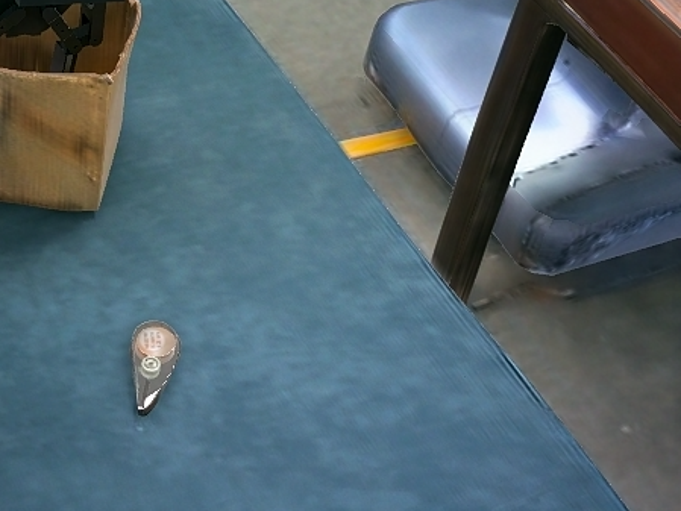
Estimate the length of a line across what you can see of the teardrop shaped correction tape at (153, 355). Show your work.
True span ≈ 3.4 cm
Edges: (131, 368), (174, 368)
Apparent span = 174 - 131 = 43 px
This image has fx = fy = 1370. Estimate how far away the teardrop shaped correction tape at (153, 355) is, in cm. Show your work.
Depth = focal length * true span / apparent span = 1370 * 3.4 / 43 = 108.3 cm
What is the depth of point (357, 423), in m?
1.103
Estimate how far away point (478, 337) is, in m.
1.189
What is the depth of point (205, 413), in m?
1.087
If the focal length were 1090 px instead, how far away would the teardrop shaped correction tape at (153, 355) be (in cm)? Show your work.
Depth = focal length * true span / apparent span = 1090 * 3.4 / 43 = 86.2 cm
